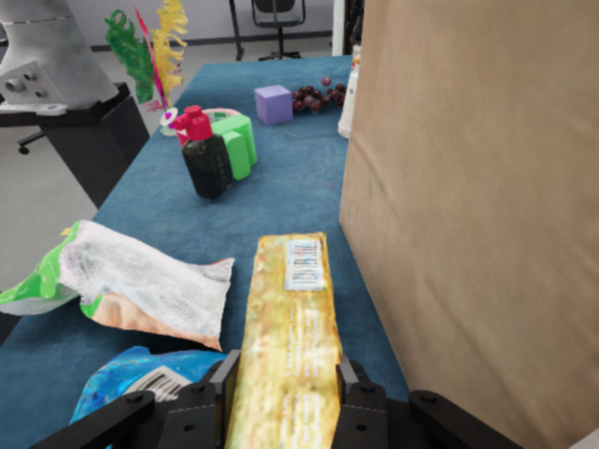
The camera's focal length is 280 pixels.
State the up/down offset of the green toy block from the gripper's pointing line in the gripper's frame.
(A) 18.8 centimeters down (B) 18.8 centimeters up
=> B
Can you tell me how I should move the hand, sideways, vertically and forward or back, to get to the black bottle seen at column 207, row 156?
(A) 9.6 centimeters to the left; 16.3 centimeters up; 15.7 centimeters forward (B) 9.6 centimeters to the right; 16.3 centimeters down; 15.7 centimeters forward (C) 9.6 centimeters to the left; 16.3 centimeters down; 15.7 centimeters forward (D) 9.6 centimeters to the right; 16.3 centimeters up; 15.7 centimeters forward
=> A
Relative to my gripper, is the green toy block on the left or the right?
(A) right (B) left
=> B
